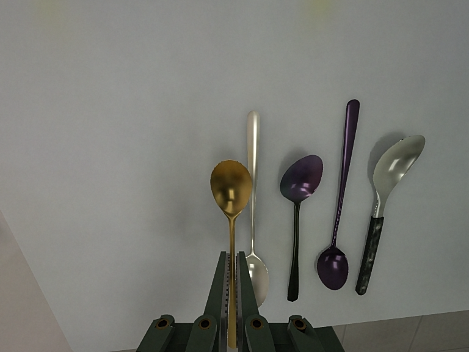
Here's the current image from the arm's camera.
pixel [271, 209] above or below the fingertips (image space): above
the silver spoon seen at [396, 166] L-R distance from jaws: right: 16.5 cm
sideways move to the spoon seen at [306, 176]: right: 7.2 cm
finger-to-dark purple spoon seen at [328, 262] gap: 13.2 cm
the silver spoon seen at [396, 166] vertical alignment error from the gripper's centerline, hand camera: up: 8.4 cm
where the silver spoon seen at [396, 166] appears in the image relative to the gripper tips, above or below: above
